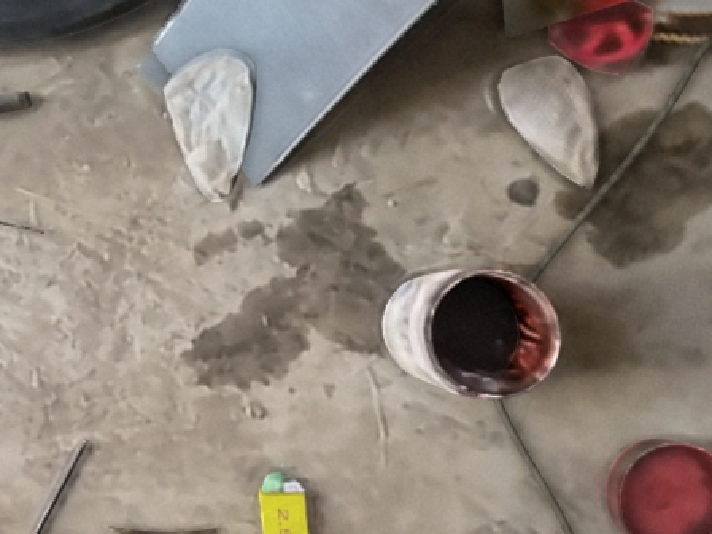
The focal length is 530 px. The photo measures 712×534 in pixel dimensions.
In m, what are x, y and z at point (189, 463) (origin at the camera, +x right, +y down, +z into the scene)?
(-0.153, 0.175, 0.454)

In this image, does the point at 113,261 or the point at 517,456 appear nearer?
the point at 113,261

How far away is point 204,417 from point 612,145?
1.464 feet

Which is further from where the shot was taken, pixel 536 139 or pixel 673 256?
pixel 673 256

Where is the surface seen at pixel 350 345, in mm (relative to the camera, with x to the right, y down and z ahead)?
(-17, 70, 501)

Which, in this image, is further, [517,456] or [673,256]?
[673,256]

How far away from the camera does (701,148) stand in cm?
60.2

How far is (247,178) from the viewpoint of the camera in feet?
1.596

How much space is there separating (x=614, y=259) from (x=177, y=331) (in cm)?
39.7

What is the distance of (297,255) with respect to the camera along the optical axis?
19.46 inches

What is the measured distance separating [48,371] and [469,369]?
35.9 cm

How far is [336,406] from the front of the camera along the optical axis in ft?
1.620

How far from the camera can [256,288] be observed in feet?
1.580

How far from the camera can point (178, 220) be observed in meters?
0.466

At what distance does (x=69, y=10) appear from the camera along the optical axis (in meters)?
0.407

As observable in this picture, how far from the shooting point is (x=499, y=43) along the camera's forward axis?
0.561 m

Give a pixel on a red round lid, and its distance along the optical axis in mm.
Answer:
[657,499], 561 mm

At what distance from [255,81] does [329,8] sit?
82 millimetres
